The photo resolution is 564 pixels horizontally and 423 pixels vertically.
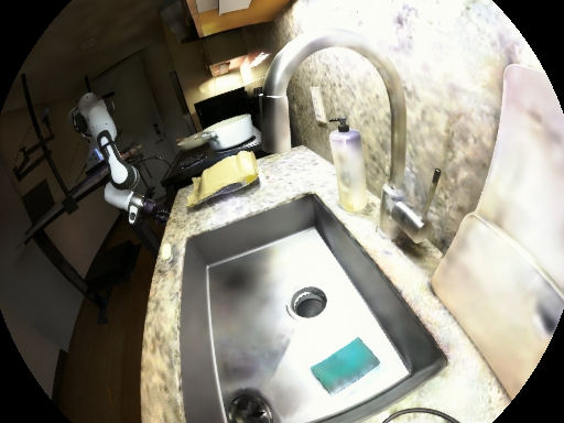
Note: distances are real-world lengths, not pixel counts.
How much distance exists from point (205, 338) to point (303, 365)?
0.230 meters

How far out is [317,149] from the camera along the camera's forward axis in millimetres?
758

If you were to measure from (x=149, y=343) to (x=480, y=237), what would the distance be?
1.834 ft

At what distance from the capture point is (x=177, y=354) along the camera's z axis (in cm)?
26.6

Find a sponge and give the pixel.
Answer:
(334, 368)

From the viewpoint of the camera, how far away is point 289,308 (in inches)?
17.58

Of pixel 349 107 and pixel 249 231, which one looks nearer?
pixel 349 107

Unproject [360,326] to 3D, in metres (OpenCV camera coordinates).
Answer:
(0.167, 0.244, 0.367)

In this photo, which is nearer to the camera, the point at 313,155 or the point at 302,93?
the point at 302,93

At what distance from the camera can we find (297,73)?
623mm

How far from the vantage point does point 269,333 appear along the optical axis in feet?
1.329

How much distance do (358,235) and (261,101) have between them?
12.51 inches

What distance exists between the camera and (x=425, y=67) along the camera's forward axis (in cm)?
19.5

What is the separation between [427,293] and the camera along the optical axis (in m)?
0.254

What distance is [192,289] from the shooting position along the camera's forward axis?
454 mm

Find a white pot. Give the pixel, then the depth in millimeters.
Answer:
(225,136), 841 millimeters

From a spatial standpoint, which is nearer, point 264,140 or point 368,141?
point 264,140

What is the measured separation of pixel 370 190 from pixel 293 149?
0.478 m

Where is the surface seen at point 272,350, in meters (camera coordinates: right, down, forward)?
(-0.020, 0.297, 0.369)

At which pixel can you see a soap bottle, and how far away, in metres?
(348, 181), 0.413 metres
